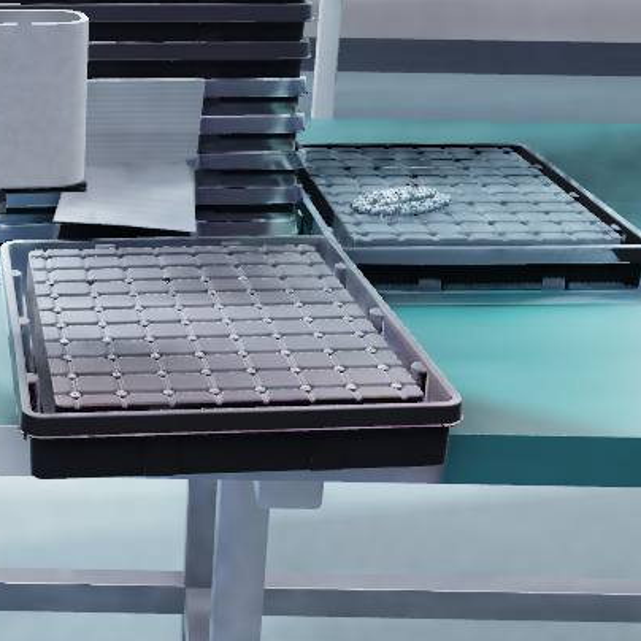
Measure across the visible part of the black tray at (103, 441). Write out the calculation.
Actual size ≈ 22.5 cm
Opposite edges: (11, 360), (420, 347)
Size in pixels = √((420 − 11)² + (360 − 347)²) = 409 px
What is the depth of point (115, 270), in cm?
89.6
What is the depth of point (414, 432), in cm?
72.2
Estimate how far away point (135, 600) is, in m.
1.698
